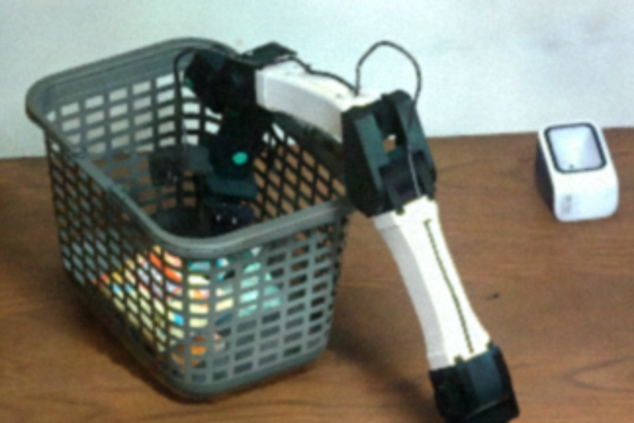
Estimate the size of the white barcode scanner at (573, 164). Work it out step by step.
Physical span ≈ 13.7 cm
Endpoints: (569, 121), (580, 219)
Apparent span = √((580 − 569)² + (219 − 121)²) = 99 px
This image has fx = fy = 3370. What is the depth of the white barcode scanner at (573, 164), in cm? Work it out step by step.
Depth = focal length × physical span ÷ apparent span = 3370 × 13.7 ÷ 99 = 466.4 cm
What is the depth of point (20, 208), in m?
4.541
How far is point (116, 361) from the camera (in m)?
4.250
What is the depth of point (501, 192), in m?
4.569
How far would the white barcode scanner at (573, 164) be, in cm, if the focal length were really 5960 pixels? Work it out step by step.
Depth = focal length × physical span ÷ apparent span = 5960 × 13.7 ÷ 99 = 824.8 cm
